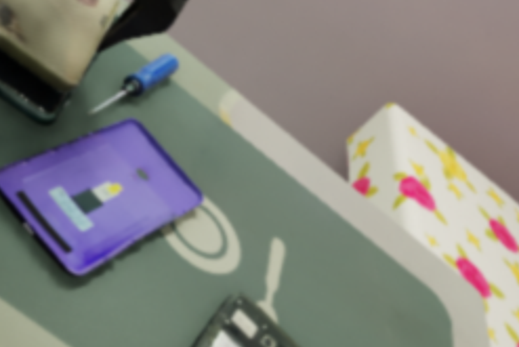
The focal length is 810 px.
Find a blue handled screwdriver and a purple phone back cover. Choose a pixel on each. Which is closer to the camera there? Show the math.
Blue handled screwdriver: pixel (162, 68), depth: about 59.7 cm
Purple phone back cover: pixel (108, 205), depth: about 47.3 cm
Comparison: 47.3 < 59.7
Closer to the camera: purple phone back cover
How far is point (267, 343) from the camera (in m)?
0.476
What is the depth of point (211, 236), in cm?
52.5
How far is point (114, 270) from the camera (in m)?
0.444
